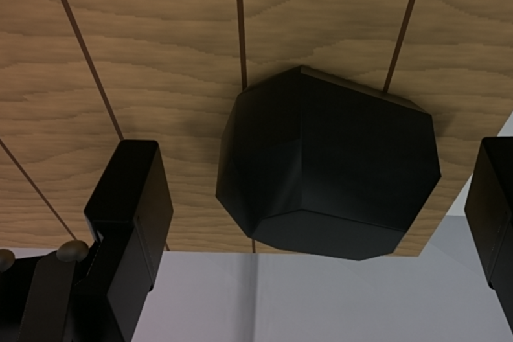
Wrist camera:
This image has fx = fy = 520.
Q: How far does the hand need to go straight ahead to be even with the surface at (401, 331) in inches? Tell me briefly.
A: Roughly 5.8 in ahead of the tips.
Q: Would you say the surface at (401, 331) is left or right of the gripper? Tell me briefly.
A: Right, as far as I can tell.
